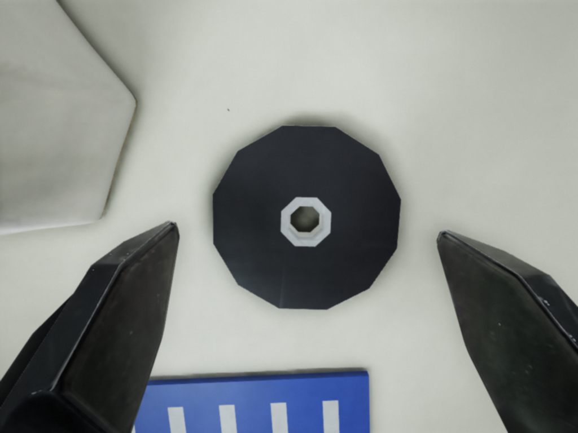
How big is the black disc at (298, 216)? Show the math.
True size ≈ 6.0 cm
Edges: (212, 214), (399, 220)
Size in the image = sqrt((399 - 212)^2 + (220 - 214)^2) = 187 px
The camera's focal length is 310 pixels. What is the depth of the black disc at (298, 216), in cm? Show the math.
Depth = focal length * true size / size in the image = 310 * 6.0 / 187 = 9.9 cm
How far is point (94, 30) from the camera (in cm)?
10.2
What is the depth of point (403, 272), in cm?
11.4
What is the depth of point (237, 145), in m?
0.11
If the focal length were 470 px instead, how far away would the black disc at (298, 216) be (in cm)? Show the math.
Depth = focal length * true size / size in the image = 470 * 6.0 / 187 = 15.1 cm
